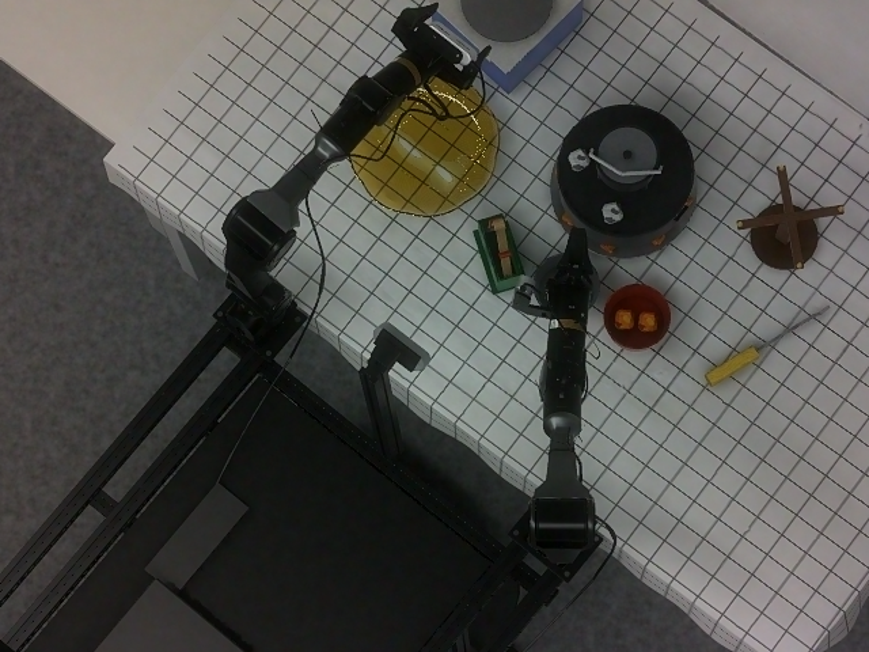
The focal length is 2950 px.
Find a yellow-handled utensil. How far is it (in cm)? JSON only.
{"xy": [735, 364], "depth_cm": 472.6}
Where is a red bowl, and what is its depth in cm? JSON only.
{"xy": [622, 299], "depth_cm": 477.4}
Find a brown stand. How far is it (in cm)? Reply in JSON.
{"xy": [785, 226], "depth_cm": 469.7}
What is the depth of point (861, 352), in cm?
474.9
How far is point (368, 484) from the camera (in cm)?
475.8
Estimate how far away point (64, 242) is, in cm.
561.4
